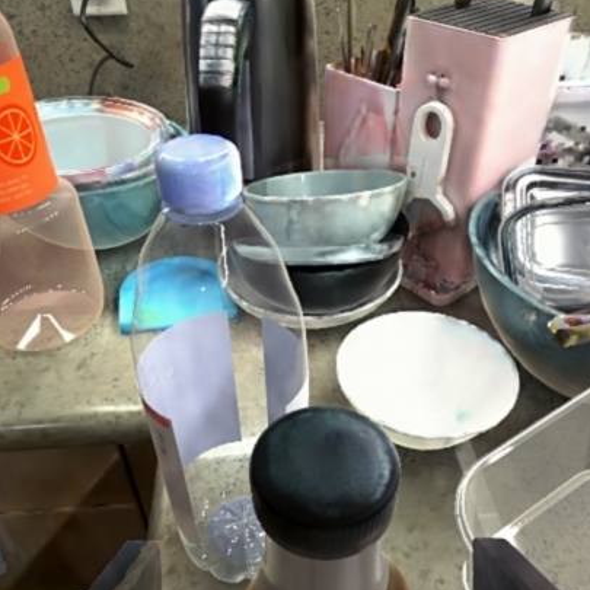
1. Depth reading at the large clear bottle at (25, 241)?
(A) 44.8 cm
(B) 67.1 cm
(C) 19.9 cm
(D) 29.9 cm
(A)
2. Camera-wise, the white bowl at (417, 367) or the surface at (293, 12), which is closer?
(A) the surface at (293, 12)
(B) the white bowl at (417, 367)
(B)
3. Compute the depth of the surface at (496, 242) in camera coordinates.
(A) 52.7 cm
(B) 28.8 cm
(A)
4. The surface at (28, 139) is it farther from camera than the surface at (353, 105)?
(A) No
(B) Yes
(A)
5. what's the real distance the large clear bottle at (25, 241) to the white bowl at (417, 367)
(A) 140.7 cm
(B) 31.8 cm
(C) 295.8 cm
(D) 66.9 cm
(B)
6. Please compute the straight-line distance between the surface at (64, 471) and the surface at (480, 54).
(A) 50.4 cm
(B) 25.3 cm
(A)
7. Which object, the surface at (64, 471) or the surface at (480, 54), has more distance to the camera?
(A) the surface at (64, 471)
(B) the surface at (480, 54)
(A)
